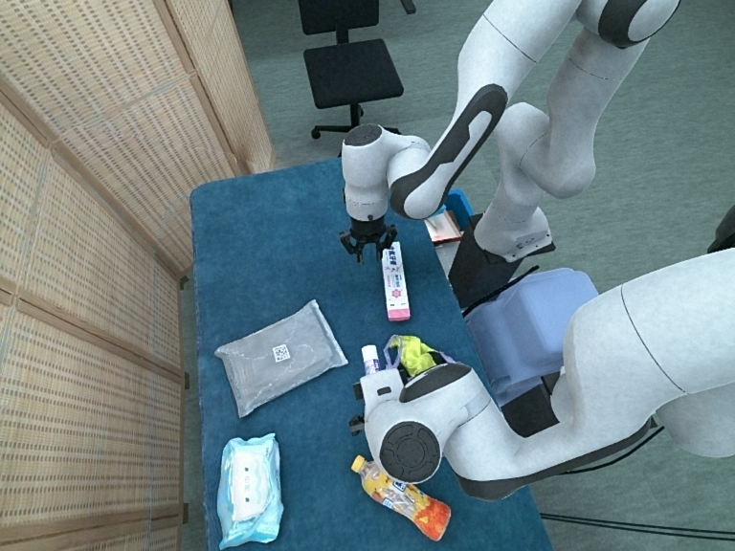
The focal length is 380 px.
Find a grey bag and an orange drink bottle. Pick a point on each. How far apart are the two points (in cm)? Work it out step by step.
Grey bag: pixel (315, 348), depth ≈ 96.0 cm
Orange drink bottle: pixel (381, 491), depth ≈ 78.3 cm
Offset in the image plane ≈ 30.4 cm
Depth offset = 96.0 - 78.3 = 17.7 cm
Distance = √(offset in the image plane² + depth offset²) = √(30.4² + 17.7²) = 35.2 cm
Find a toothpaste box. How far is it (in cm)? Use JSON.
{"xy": [400, 301], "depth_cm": 100.4}
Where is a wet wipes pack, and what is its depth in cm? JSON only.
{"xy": [260, 505], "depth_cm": 76.9}
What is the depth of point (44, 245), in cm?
100.4
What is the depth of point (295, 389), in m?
0.940
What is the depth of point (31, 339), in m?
0.892
